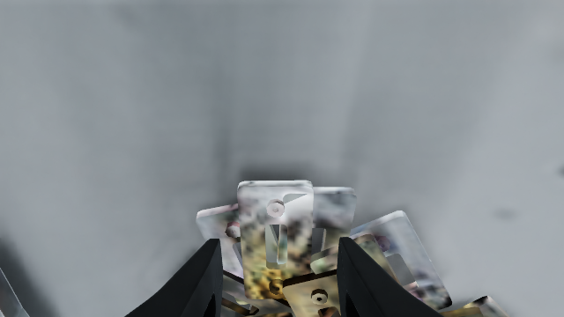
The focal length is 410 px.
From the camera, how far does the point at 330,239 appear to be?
0.133 metres

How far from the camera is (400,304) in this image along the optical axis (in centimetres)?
7.5

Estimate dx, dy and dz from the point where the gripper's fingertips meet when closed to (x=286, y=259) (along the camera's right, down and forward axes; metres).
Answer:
(0.002, 0.006, 0.021)

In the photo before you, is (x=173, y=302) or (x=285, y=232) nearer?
(x=173, y=302)

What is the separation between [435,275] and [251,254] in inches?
2.57

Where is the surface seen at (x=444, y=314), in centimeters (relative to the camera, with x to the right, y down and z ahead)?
(6.5, 6.2, 16.3)

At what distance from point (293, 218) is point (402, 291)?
5.1cm

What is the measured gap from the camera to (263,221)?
0.126 meters

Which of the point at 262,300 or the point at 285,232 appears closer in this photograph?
the point at 285,232

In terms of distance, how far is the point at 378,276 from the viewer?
0.086m

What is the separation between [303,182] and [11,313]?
0.106 m

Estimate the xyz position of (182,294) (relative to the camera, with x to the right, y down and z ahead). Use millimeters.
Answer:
(-19, 26, 79)

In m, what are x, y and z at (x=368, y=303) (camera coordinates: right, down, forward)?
(0.017, 0.028, 0.081)

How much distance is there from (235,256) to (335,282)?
0.113 ft

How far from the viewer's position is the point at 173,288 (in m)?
0.082

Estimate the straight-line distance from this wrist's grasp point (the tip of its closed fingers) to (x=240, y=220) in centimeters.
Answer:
1.8

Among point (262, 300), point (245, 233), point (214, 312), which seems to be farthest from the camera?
point (262, 300)

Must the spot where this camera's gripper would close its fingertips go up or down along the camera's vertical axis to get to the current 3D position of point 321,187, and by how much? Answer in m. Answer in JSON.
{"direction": "up", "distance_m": 0.018}

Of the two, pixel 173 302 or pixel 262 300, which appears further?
pixel 262 300

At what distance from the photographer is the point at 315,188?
0.405ft

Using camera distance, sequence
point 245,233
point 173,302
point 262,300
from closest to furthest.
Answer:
point 173,302 < point 245,233 < point 262,300

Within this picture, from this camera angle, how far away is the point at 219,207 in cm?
13.1

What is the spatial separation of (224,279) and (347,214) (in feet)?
0.167

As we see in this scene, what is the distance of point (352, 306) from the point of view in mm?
103

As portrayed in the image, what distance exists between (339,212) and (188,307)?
0.062 metres

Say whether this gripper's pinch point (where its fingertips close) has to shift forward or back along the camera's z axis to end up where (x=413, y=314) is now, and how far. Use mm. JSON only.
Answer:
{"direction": "back", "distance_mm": 45}

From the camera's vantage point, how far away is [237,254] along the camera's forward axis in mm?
142
